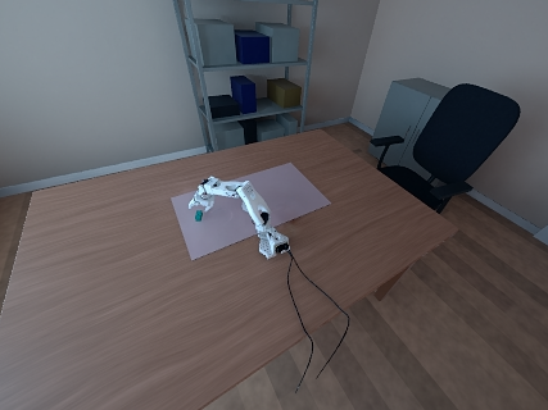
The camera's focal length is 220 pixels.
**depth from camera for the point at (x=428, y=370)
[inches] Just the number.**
44.8

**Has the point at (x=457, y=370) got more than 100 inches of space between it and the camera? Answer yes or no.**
No.

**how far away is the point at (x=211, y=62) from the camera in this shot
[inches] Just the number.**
70.4

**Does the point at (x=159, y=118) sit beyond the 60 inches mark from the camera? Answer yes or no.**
Yes.

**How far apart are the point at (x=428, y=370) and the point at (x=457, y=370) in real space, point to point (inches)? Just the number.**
6.7

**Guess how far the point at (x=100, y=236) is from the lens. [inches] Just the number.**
34.2

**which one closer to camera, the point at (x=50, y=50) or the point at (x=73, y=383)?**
point at (x=73, y=383)

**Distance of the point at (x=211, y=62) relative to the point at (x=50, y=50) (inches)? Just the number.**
40.7

